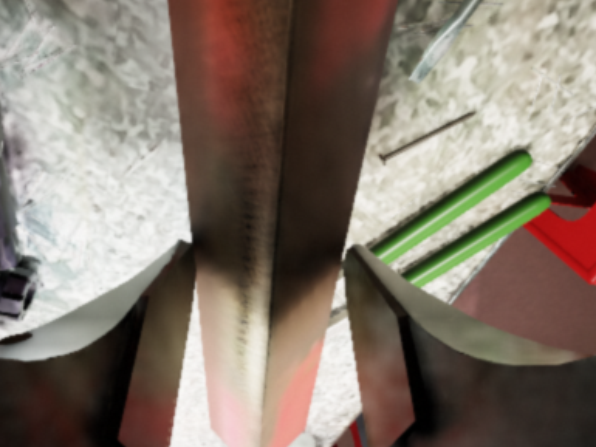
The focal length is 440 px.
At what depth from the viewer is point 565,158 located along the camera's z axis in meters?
0.210

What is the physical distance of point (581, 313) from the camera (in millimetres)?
1718

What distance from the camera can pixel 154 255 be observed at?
215 mm

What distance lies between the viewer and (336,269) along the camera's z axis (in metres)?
0.153

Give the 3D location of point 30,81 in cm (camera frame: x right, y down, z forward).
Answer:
(-9.5, -5.0, 15.2)

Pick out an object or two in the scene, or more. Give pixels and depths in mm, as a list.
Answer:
- green handled pliers [474,194]: 204 mm
- angled metal strip [311,36]: 84 mm

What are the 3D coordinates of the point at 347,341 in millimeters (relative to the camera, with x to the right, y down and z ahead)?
(32, 76, 287)

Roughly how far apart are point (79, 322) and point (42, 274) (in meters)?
0.157

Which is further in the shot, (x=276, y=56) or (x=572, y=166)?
(x=572, y=166)

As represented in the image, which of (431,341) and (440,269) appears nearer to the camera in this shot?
(431,341)

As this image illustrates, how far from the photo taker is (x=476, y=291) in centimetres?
154.0

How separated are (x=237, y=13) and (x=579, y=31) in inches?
5.82

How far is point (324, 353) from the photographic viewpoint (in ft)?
0.961

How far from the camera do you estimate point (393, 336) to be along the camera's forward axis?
0.307ft

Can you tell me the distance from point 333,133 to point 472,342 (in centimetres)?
5.6

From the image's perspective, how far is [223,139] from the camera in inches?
4.16

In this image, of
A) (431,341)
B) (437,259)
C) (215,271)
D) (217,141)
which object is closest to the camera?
(431,341)

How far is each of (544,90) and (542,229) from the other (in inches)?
31.42
